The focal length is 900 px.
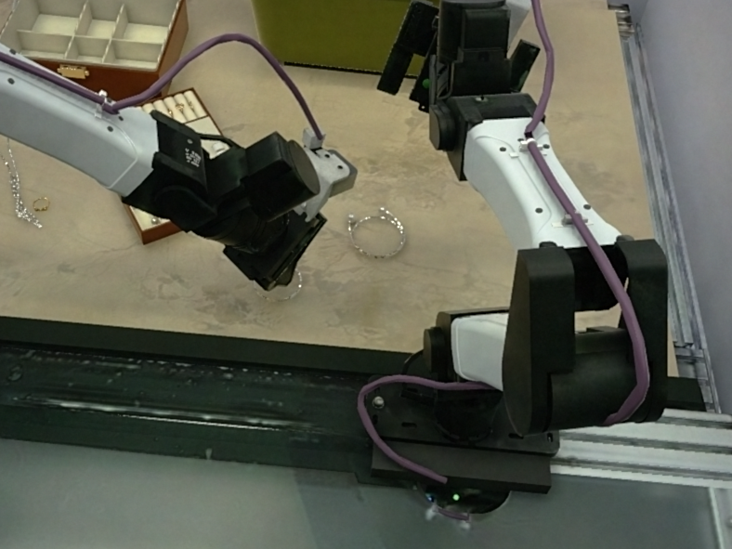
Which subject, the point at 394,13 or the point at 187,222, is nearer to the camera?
the point at 187,222

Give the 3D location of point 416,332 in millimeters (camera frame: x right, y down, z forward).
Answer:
(57, 65, 1026)

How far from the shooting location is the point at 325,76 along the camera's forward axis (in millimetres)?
1275

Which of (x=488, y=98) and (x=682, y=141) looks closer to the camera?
(x=488, y=98)

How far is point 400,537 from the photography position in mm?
882

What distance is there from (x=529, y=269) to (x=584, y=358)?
0.072m

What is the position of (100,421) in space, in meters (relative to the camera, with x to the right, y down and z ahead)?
(-0.276, 0.152, 0.937)

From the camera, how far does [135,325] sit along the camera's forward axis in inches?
39.64

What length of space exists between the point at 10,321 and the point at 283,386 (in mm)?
315

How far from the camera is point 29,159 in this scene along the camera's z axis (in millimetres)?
1145

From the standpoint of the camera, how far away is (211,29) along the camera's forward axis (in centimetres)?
132.2

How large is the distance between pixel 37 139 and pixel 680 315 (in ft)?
2.470

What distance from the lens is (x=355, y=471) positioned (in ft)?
3.020

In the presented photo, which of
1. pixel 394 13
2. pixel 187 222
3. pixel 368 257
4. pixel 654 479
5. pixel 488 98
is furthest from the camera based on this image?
pixel 394 13

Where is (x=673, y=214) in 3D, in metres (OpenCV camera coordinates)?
(0.420, -0.083, 1.242)

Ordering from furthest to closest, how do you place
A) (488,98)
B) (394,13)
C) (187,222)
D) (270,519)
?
1. (394,13)
2. (270,519)
3. (187,222)
4. (488,98)

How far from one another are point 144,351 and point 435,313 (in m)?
0.330

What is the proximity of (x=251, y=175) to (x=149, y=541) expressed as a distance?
0.364 meters

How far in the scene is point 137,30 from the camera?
1.303 metres

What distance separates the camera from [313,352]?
1001mm

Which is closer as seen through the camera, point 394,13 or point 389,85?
point 389,85

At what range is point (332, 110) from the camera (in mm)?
1235

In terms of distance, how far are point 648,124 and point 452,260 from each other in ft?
1.319
